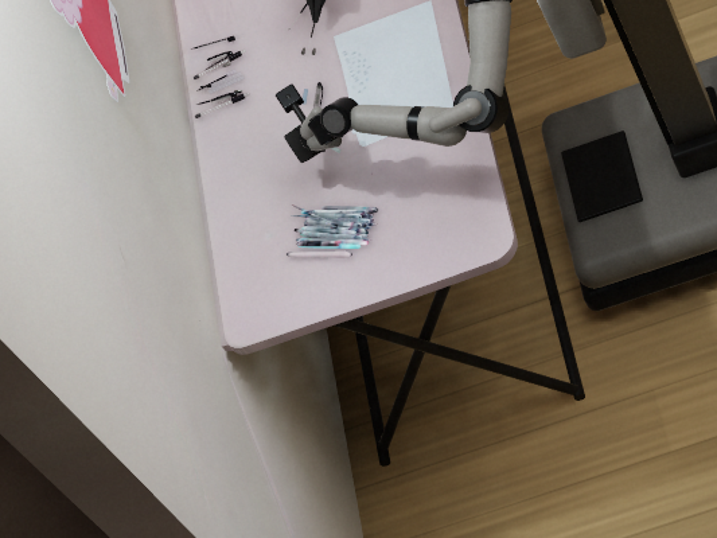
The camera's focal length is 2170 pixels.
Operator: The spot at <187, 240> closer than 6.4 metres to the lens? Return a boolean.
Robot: True
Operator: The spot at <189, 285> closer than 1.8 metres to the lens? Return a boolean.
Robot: False
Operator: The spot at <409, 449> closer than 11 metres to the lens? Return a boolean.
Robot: True
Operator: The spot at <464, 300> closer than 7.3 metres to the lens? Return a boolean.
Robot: True
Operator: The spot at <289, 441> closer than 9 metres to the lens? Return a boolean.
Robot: True
